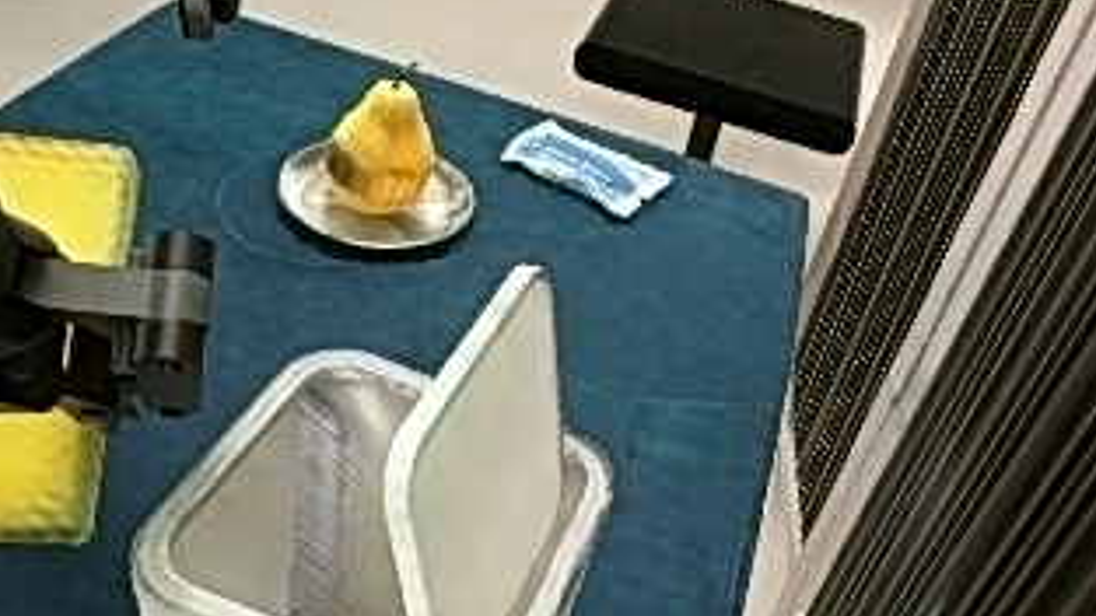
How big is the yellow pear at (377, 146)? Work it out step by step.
Actual size ≈ 8.6 cm
Edges: (368, 91), (388, 212)
Size in pixels = sqrt((388 - 368)^2 + (212 - 91)^2) = 123 px
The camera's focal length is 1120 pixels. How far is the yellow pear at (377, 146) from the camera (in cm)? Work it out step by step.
Depth = focal length * actual size / size in pixels = 1120 * 8.6 / 123 = 78.3 cm
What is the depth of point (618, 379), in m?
0.735
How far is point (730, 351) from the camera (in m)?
0.783
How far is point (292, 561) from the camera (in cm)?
51.3
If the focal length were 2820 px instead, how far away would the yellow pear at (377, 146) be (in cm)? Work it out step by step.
Depth = focal length * actual size / size in pixels = 2820 * 8.6 / 123 = 197.2 cm
